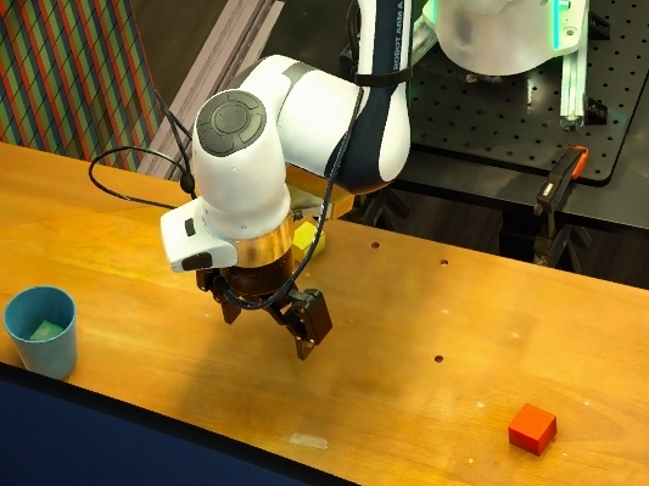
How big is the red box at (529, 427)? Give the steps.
True span ≈ 4.9 cm
Opposite edges: (512, 419), (552, 439)
Span in pixels = √((552 - 512)² + (439 - 419)²) = 45 px
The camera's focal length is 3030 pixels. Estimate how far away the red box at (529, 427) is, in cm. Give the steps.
Distance from the camera = focal length × true span / span in pixels = 3030 × 4.9 / 45 = 329.9 cm
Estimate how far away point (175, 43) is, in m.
4.571
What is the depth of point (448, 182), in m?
3.392
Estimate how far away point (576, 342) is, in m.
3.236
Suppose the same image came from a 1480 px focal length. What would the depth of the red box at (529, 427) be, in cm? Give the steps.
Distance from the camera = focal length × true span / span in pixels = 1480 × 4.9 / 45 = 161.2 cm
